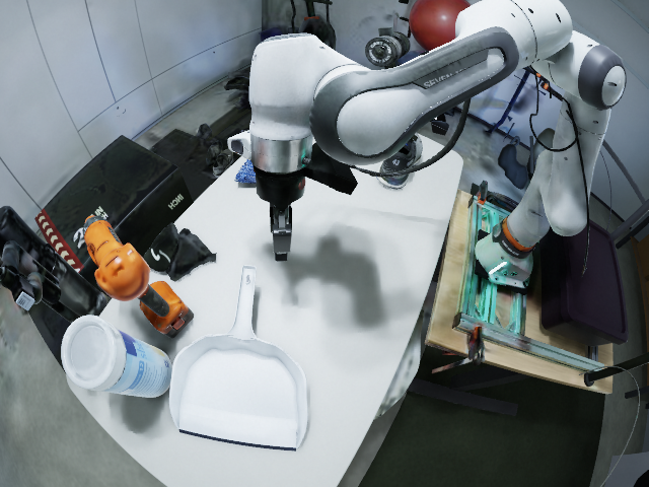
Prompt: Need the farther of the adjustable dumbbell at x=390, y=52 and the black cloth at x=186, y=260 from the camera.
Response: The adjustable dumbbell.

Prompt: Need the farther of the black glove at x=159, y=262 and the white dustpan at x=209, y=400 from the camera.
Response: The black glove.

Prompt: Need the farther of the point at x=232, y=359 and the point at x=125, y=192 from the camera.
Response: The point at x=125, y=192.

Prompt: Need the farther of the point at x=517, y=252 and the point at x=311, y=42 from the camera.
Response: The point at x=517, y=252.

